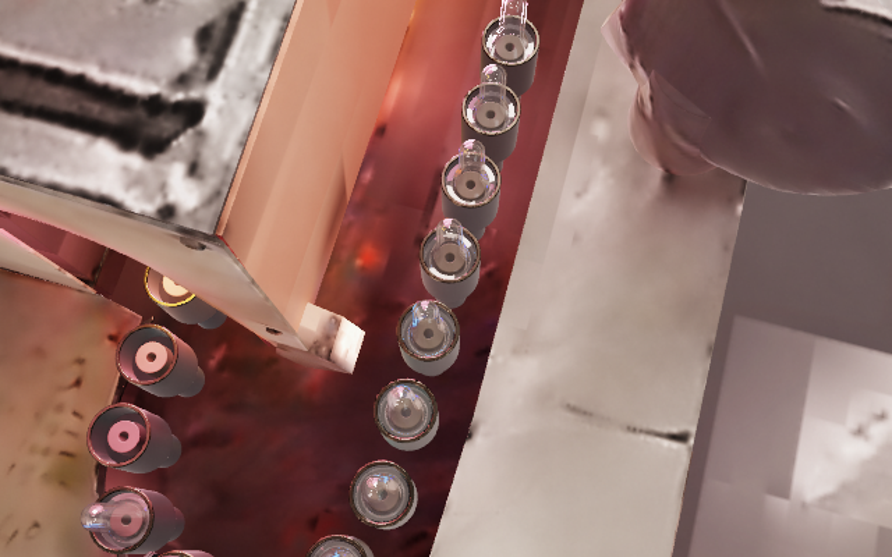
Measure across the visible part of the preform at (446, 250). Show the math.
Physical size ~ 3.0 cm
Opposite edges: (426, 261), (467, 239)
Size in pixels = sqrt((467 - 426)**2 + (261 - 239)**2) = 47 px
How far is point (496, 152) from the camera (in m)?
0.61
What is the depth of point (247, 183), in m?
0.34
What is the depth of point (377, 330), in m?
0.66
